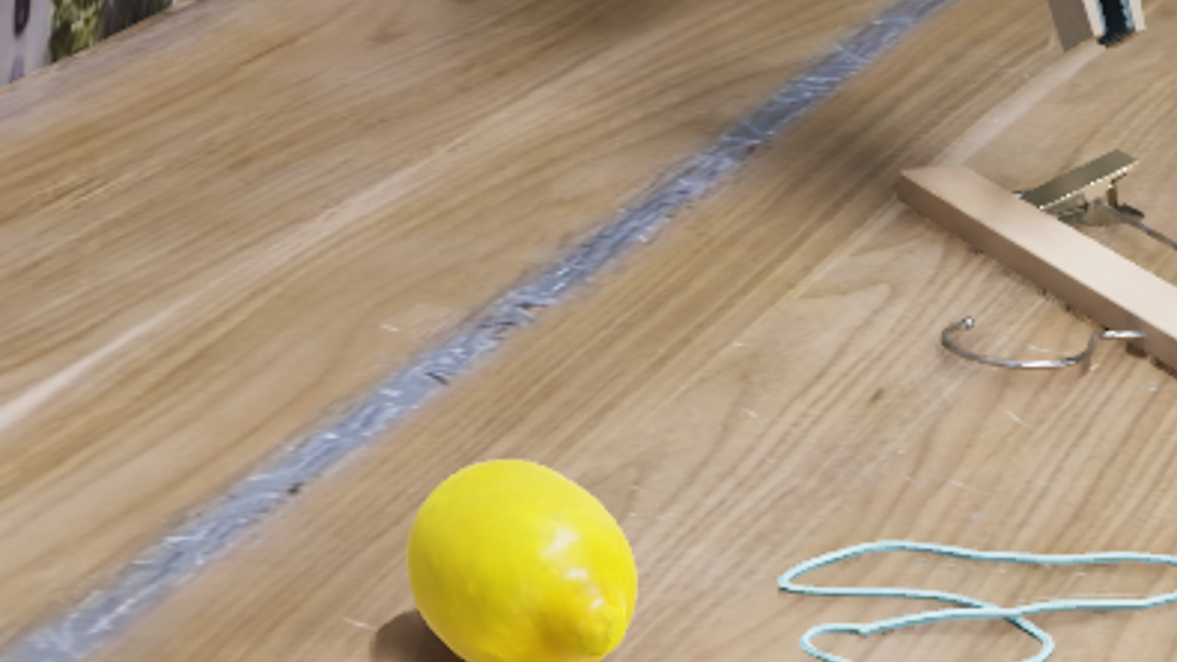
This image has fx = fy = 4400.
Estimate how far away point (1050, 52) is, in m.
1.90
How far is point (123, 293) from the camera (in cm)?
148.5
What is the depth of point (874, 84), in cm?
182.1
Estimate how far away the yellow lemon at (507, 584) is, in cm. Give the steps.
Real size ≈ 5.7 cm
Edges: (447, 646), (595, 497)
Apparent size = √((595 − 447)² + (646 − 497)²) = 210 px
Distance from the camera = focal length × real size / apparent size = 4400 × 5.7 / 210 = 119.4 cm
